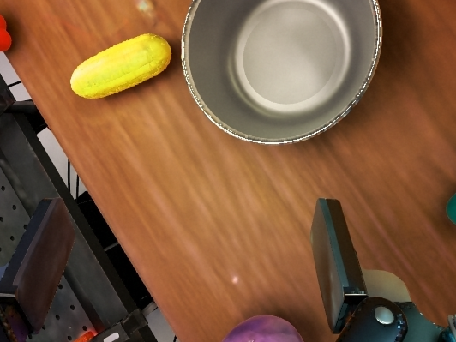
(1) I need the width of the yellow corn located at (124, 68).
Solution: Maybe 32 mm.
